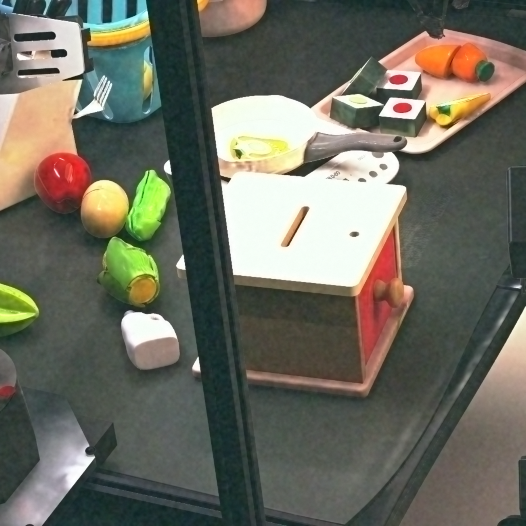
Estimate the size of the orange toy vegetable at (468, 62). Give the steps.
Real span ≈ 4.1 cm
Endpoints: (456, 53), (489, 78)
Apparent span = sqrt((489 - 456)^2 + (78 - 53)^2) = 41 px
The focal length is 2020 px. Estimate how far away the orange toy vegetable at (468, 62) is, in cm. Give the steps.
Distance = focal length * real span / apparent span = 2020 * 4.1 / 41 = 202.0 cm
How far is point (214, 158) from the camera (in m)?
1.101
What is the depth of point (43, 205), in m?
1.916
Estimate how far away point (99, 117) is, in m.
2.033
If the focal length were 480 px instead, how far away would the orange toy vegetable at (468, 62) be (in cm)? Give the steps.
Distance = focal length * real span / apparent span = 480 * 4.1 / 41 = 48.0 cm
